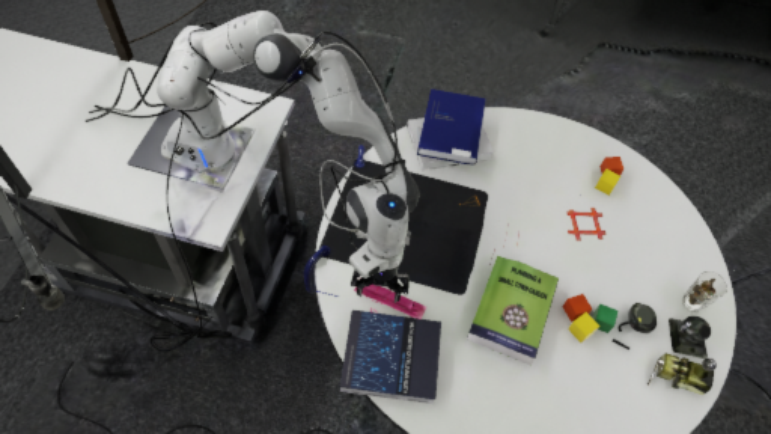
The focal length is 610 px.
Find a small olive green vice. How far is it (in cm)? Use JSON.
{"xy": [699, 372], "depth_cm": 153.7}
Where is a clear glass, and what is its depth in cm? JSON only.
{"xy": [714, 284], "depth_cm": 165.9}
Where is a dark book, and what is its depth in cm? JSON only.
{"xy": [411, 359], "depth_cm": 153.7}
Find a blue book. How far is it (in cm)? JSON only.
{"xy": [457, 143], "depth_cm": 189.5}
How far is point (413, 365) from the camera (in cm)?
152.9
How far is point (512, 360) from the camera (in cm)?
159.9
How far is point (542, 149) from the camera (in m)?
2.00
